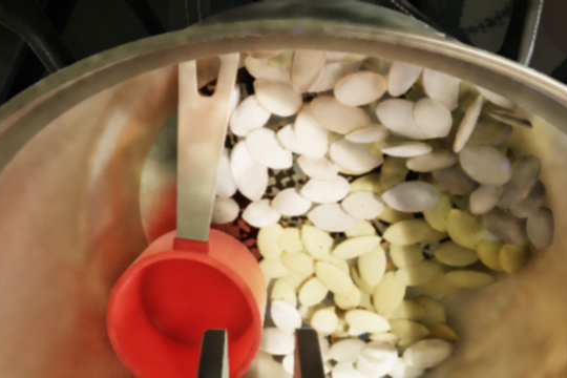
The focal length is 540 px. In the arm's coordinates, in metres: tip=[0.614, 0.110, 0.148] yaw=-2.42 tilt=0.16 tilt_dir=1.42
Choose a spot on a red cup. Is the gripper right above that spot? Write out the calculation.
Red cup: pixel (159, 343)
Where the gripper would land: (276, 251)
Gap right in the picture ≈ -0.043 m
Gap up in the picture ≈ -0.033 m
Picture right, in the arm's axes = (cos(yaw), sin(yaw)) = (cos(-2.42), sin(-2.42)) = (-0.751, -0.661)
Picture up, in the arm's axes = (-sin(yaw), cos(yaw)) = (0.661, -0.751)
Move = gap right × picture right + gap up × picture up = -0.043 × (-0.751, -0.661) + (-0.033) × (0.661, -0.751) = (0.010, 0.053) m
Target = tip + move = (0.614, 0.110) + (0.010, 0.053) = (0.624, 0.163) m
Distance to move = √(0.010² + 0.053²) = 0.054 m
Lined up (within 0.02 m)? 0.054 ≥ 0.02, so no
